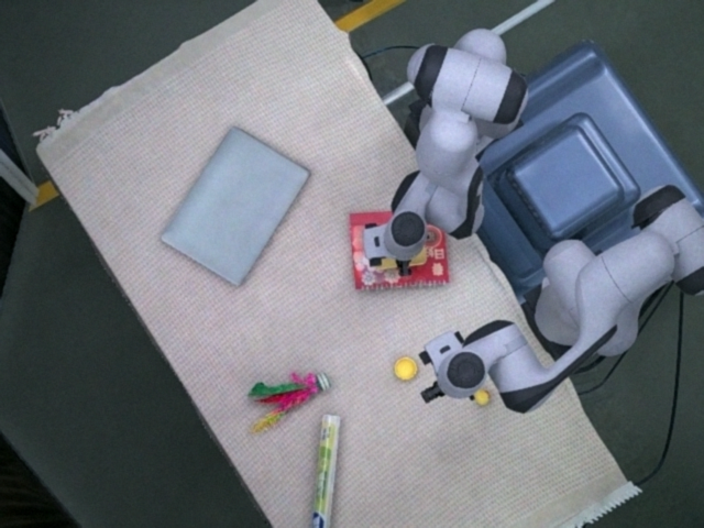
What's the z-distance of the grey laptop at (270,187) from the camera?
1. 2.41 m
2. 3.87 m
2
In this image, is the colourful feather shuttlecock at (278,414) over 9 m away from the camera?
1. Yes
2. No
2
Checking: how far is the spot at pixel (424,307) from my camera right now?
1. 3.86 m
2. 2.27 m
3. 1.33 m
1
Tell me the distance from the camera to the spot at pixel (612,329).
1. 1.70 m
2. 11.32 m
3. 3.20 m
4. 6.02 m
3
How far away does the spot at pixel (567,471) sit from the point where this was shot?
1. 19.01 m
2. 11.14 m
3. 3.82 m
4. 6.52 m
3
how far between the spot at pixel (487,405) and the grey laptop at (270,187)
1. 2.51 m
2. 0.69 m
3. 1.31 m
2
